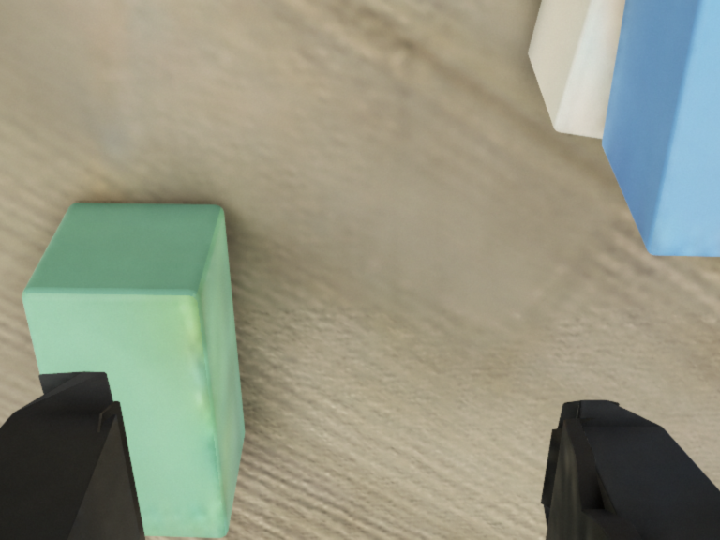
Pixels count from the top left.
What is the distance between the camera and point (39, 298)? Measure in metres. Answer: About 0.151 metres
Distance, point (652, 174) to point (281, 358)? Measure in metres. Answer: About 0.104 metres
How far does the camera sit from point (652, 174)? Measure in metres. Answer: About 0.109 metres
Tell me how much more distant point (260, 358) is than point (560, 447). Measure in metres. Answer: About 0.089 metres
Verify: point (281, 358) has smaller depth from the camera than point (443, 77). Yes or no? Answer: No
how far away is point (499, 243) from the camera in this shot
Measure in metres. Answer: About 0.179 metres
